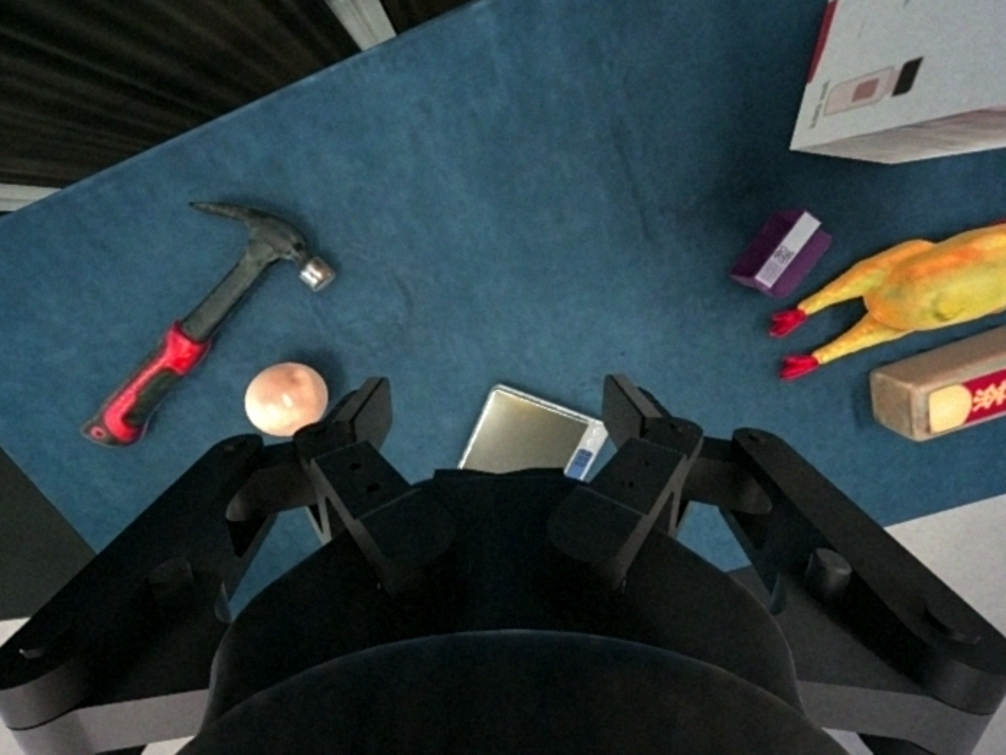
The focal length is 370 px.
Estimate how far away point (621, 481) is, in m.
0.074
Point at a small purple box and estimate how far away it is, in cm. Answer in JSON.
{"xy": [801, 236], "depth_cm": 28.4}
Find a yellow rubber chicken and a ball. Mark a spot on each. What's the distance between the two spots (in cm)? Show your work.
Yellow rubber chicken: pixel (983, 264), depth ≈ 26.7 cm
Ball: pixel (277, 402), depth ≈ 28.9 cm
Offset across the image ≈ 53.3 cm
Depth offset = 28.9 - 26.7 = 2.2 cm
Distance = √(offset across the image² + depth offset²) = √(53.3² + 2.2²) = 53.3 cm
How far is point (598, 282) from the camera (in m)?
0.324
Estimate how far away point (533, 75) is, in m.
0.278
